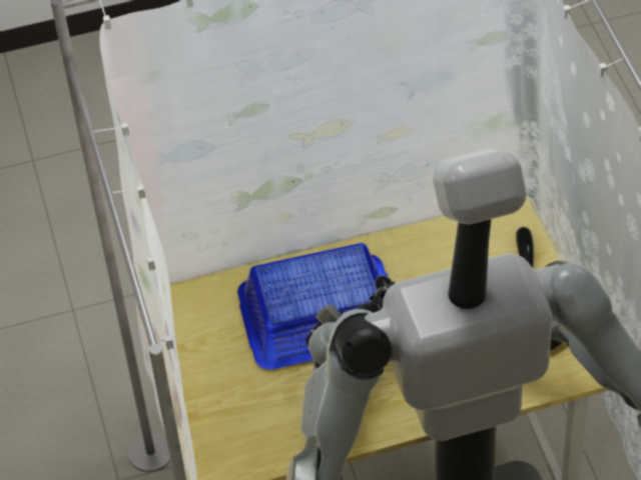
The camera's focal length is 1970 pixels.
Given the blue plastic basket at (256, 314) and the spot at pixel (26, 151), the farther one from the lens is the spot at pixel (26, 151).
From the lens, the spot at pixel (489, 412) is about 4.00 meters away.
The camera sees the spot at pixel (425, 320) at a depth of 3.78 meters.
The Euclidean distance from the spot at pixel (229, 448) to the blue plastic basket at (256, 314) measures 0.34 meters.
